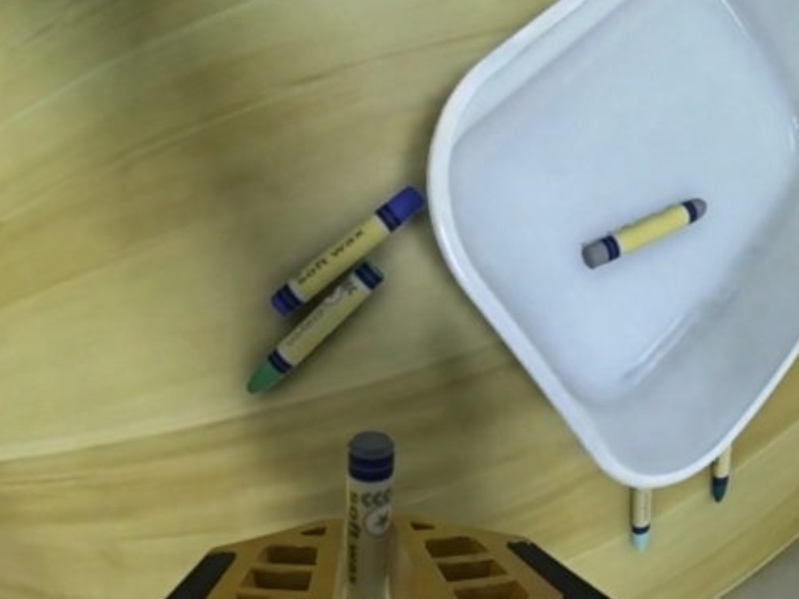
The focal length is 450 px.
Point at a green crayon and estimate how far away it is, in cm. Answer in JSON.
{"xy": [368, 269], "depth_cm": 16.7}
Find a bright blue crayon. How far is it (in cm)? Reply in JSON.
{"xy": [325, 264], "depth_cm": 16.8}
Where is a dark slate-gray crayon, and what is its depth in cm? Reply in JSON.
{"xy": [371, 479], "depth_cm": 8.7}
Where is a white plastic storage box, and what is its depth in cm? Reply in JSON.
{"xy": [740, 63], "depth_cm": 15.9}
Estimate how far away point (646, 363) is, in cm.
17.2
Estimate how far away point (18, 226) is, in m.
0.18
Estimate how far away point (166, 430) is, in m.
0.19
